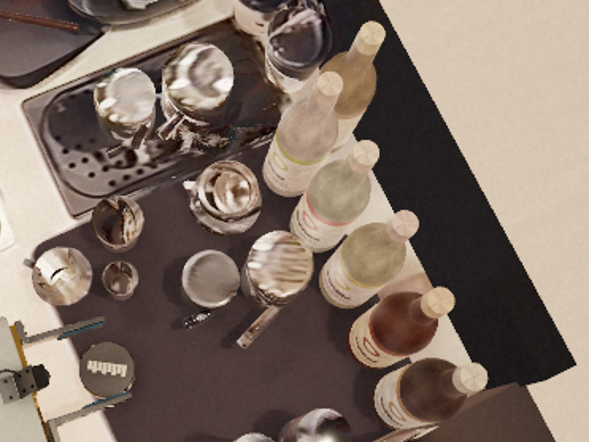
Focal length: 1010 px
3D distance between the spot at pixel (100, 301) and the spot at pixel (245, 127): 1.0 feet
the spot at pixel (302, 64) depth from viewpoint: 4.0 feet
estimated depth of the shiny metal container seen at (281, 282): 3.8 feet
the spot at pixel (218, 64) depth (from camera): 4.0 feet
Euclidean the spot at pixel (218, 64)–the spot at pixel (302, 64): 0.3 feet
range to the spot at pixel (243, 174): 4.1 feet
the spot at pixel (148, 255) distance from viewpoint: 4.1 feet
the spot at pixel (245, 127) depth from viewpoint: 4.3 feet
